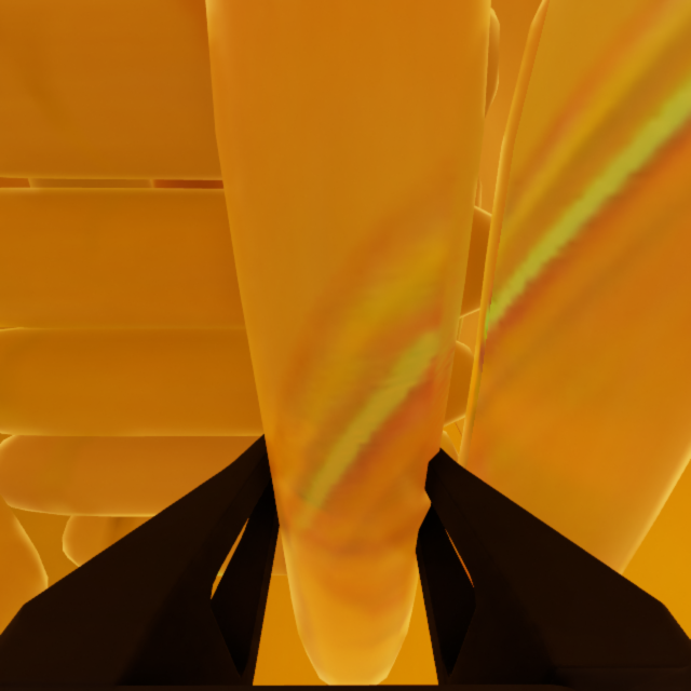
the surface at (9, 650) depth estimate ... 4 centimeters
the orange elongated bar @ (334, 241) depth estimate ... 5 centimeters
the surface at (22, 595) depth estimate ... 14 centimeters
